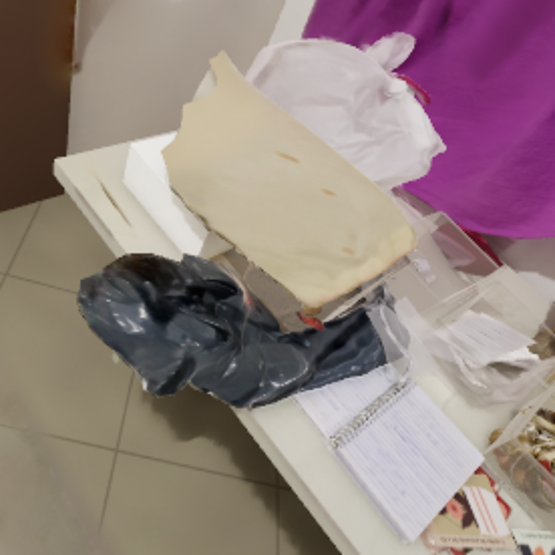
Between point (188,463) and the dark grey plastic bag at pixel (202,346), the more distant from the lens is point (188,463).
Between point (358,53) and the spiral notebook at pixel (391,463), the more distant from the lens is point (358,53).
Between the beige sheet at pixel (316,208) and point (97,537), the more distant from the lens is point (97,537).
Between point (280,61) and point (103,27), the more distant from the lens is point (103,27).
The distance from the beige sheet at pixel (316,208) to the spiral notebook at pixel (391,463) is 0.26 m.
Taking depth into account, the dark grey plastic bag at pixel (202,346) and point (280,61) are 0.41 m apart.
